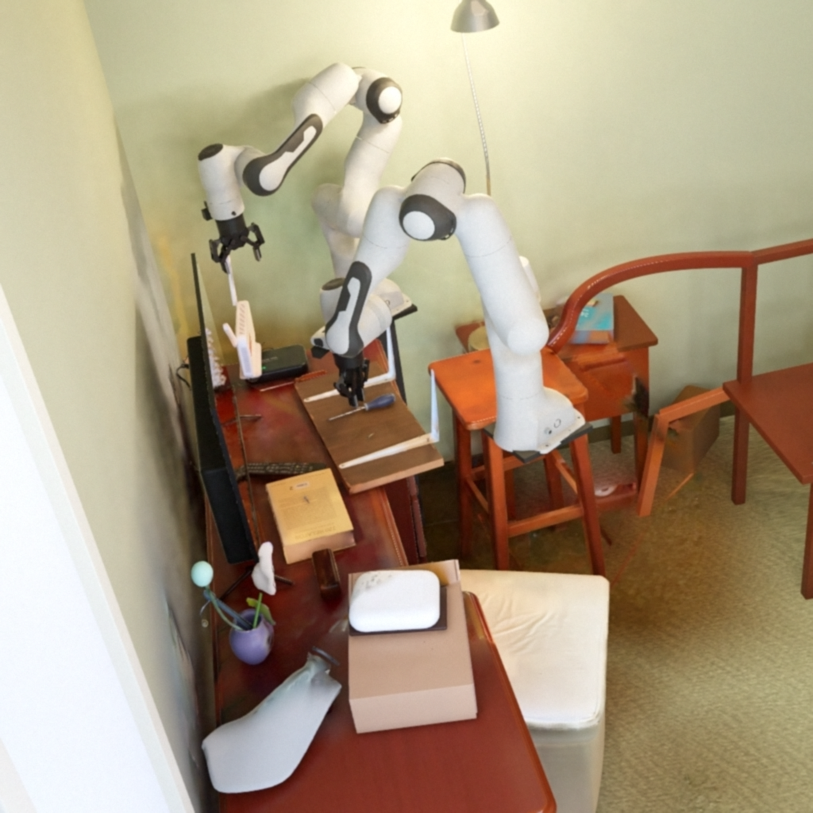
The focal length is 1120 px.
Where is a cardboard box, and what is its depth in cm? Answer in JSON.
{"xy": [387, 685], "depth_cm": 198.3}
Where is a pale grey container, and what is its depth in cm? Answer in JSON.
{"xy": [272, 747], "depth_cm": 196.2}
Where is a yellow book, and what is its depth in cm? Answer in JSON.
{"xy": [334, 523], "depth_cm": 244.4}
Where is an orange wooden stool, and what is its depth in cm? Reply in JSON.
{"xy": [469, 384], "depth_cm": 304.6}
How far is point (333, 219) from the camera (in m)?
3.05
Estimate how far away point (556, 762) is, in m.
2.52
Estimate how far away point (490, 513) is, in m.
3.11
